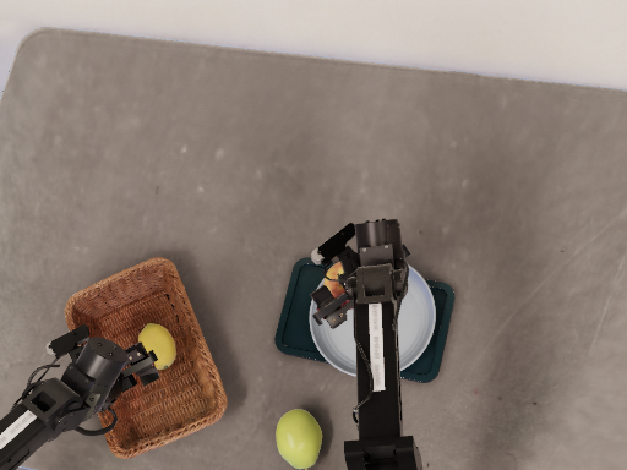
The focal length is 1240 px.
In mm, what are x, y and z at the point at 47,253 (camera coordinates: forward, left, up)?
(2128, 455, -32)

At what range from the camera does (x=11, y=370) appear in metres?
2.07

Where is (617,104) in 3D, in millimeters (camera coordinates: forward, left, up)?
(2014, -492, 211)

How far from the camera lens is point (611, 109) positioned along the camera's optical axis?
79.27 inches

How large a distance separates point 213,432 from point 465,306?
445mm

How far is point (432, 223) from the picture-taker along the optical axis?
2010 millimetres

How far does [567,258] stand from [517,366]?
189 millimetres

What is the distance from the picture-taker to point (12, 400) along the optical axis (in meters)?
2.05

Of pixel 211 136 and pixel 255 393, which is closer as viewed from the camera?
pixel 255 393

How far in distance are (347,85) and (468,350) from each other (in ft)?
1.67

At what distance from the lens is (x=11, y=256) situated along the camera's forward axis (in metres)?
2.14

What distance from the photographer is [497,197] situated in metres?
2.00

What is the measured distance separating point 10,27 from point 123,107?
317mm

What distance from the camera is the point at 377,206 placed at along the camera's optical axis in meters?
2.04

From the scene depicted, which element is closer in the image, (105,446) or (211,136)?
(105,446)

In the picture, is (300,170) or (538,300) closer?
(538,300)

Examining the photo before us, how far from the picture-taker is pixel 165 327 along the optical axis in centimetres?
202.6

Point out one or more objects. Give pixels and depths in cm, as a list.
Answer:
- green fruit (299, 444): 186.5 cm
